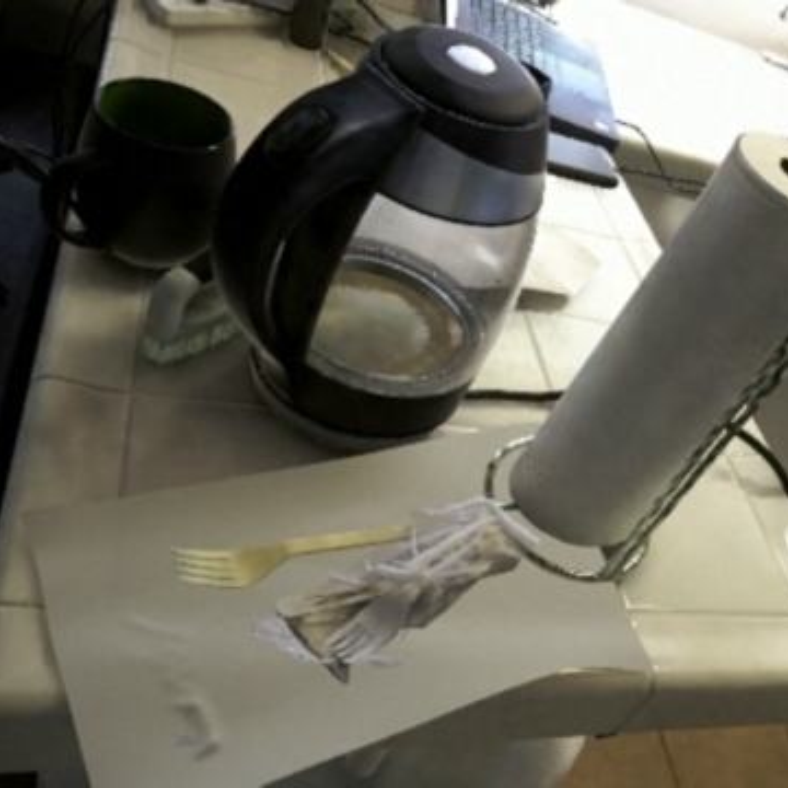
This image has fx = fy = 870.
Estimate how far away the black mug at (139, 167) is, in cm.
60.8
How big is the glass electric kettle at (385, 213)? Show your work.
True size ≈ 24.7 cm
Edges: (289, 406), (475, 35)
Size in the image = √((475 − 289)² + (406 − 35)²) = 415 px
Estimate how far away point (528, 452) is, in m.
0.587
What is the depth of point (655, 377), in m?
0.484
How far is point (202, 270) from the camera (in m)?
0.551
